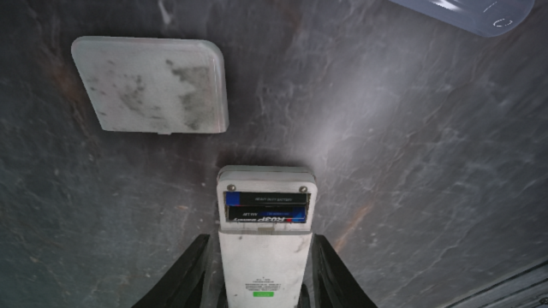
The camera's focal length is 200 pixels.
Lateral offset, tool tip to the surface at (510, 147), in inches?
right by 5.3 inches
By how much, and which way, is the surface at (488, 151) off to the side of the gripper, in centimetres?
right by 12.2 centimetres
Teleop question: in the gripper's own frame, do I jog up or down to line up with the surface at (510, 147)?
up
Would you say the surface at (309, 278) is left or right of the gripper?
right
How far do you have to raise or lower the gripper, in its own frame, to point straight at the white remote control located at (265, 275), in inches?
down by 2.0 inches
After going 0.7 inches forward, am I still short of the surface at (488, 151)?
yep
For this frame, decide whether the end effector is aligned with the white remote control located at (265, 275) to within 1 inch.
nope
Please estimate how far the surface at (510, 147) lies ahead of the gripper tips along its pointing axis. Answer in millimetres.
33 millimetres
